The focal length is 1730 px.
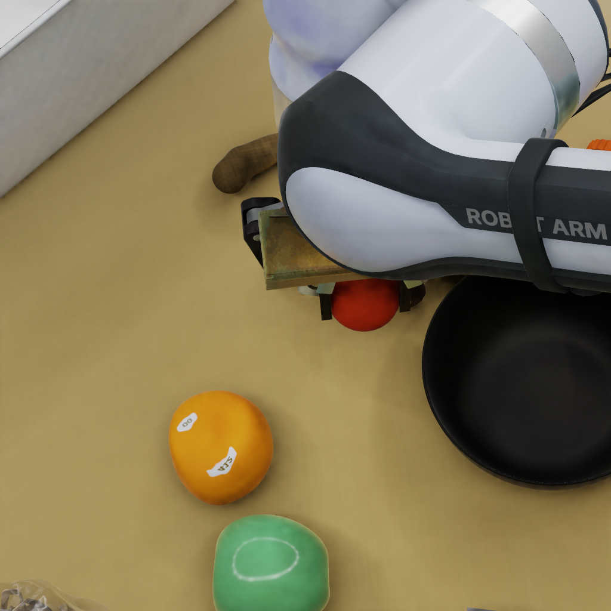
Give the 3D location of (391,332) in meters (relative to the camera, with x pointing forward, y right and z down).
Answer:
(1.231, 0.061, 0.019)

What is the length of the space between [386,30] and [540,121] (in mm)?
82

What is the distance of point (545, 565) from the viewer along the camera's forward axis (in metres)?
1.151

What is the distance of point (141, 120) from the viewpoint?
52.01 inches

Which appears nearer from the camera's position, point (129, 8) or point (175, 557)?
point (175, 557)

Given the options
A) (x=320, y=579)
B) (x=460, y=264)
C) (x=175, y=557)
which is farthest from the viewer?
(x=175, y=557)

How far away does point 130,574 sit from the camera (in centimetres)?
117.3

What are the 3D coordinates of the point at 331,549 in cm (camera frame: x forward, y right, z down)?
(116.8, 1.8, 16.5)

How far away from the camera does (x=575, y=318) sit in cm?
120.7

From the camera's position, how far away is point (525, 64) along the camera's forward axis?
0.782m

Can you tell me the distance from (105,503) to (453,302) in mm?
277

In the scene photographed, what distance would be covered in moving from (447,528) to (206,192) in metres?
0.315

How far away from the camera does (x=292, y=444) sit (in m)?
1.202

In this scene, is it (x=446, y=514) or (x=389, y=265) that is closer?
(x=389, y=265)

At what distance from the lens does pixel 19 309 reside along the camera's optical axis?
126.3 cm

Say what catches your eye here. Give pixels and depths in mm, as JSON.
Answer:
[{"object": "orange fruit", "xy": [215, 422], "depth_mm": 1153}]

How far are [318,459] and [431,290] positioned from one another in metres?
0.150

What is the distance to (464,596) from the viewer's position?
1.147 m
